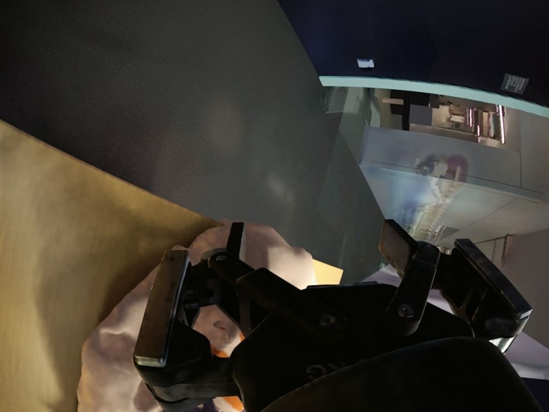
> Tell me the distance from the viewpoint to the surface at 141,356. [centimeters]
5.6 centimeters
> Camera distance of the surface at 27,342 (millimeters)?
74 millimeters
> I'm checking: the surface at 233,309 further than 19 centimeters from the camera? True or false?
false
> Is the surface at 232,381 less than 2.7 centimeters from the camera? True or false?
false
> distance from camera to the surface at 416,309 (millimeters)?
72 millimeters
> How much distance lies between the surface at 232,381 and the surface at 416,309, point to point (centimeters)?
6.0 centimeters
